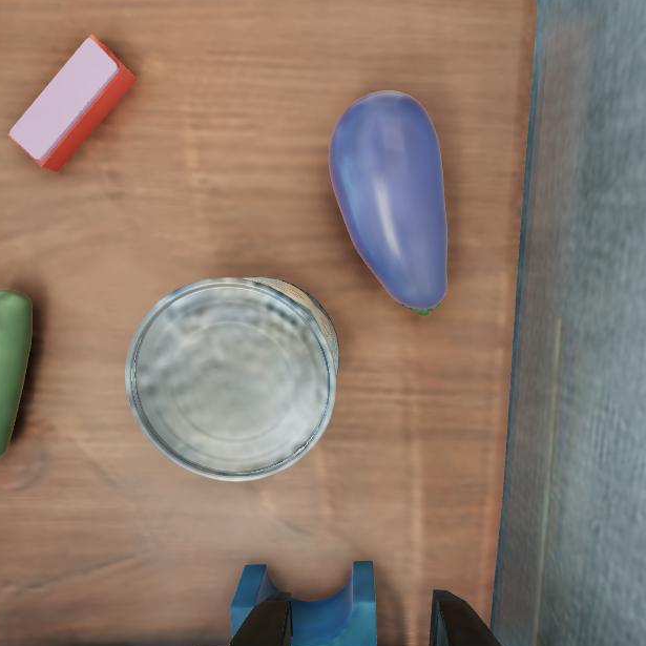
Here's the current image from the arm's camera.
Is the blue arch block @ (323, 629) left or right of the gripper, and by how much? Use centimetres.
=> Close to 1.7 centimetres left.
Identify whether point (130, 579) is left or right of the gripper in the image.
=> Left.
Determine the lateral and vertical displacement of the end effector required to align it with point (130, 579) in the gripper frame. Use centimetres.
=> Go 10.8 centimetres left and 1.2 centimetres down.
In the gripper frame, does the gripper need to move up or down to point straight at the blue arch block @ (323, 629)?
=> Go down.
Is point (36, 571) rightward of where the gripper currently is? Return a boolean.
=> false
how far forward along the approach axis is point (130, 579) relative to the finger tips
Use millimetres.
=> Point (130, 579): 47 millimetres.
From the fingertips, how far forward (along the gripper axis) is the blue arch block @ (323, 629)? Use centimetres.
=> 2.9 centimetres ahead.
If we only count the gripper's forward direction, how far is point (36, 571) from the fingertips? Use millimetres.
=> Still 45 millimetres.
